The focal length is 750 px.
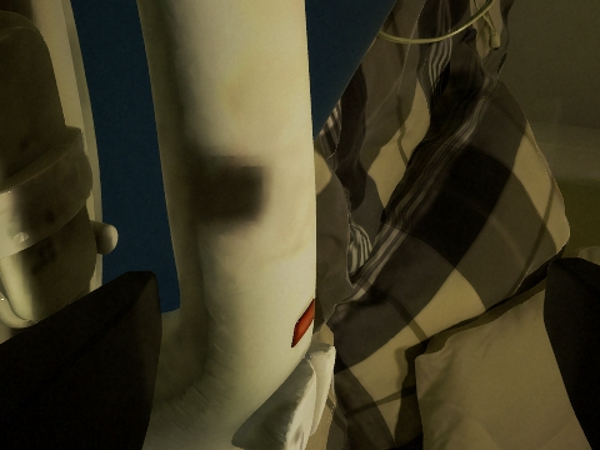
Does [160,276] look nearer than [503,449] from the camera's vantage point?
Yes

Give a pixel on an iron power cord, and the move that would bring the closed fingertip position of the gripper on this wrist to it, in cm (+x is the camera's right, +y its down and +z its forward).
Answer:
[496,39], offset (26.0, -26.3, 91.5)

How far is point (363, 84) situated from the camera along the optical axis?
64.6 cm

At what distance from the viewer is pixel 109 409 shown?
0.085 m

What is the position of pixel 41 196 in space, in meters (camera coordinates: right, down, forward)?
(-0.058, -0.006, 0.171)

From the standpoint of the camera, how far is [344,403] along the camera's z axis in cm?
77.0

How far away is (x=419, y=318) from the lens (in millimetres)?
741

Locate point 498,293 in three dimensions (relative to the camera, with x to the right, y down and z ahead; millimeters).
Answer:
(209, 72, 795)

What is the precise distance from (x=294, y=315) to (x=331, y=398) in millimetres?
601

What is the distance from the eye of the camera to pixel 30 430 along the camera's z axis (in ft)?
0.219

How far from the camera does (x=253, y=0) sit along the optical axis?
0.377ft

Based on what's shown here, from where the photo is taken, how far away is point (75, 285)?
0.636 ft

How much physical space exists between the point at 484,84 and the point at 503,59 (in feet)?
1.219

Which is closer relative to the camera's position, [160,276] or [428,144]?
[160,276]

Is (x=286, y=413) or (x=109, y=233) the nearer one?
(x=286, y=413)

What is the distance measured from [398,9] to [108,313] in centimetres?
64.8

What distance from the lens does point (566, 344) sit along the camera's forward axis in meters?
0.101

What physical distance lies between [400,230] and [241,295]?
2.125 feet
